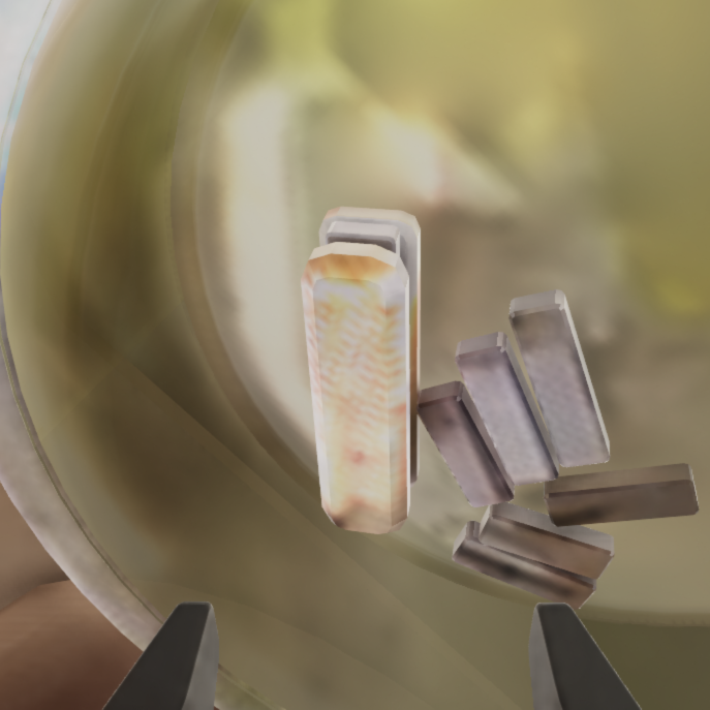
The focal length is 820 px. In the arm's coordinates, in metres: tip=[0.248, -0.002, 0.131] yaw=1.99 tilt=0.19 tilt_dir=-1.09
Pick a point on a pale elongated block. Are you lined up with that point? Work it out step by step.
Pale elongated block: pixel (382, 319)
Going straight down, the gripper lands at: (432, 364)
Error right in the picture: about -0.006 m
Error up in the picture: about 0.023 m
Picture right, in the arm's axes = (cos(yaw), sin(yaw)) = (cos(1.99), sin(1.99)) = (-0.407, 0.913)
Picture up, in the arm's axes = (-sin(yaw), cos(yaw)) = (-0.913, -0.407)
Move = error right * picture right + error up * picture up = -0.006 * (-0.407, 0.913) + 0.023 * (-0.913, -0.407) = (-0.019, -0.015) m
New position = tip + move = (0.248, -0.002) + (-0.019, -0.015) = (0.229, -0.017) m
Length of the move = sqrt((-0.019)^2 + (-0.015)^2) = 0.024 m
Lined up (within 0.02 m)? 0.024 >= 0.02, so no
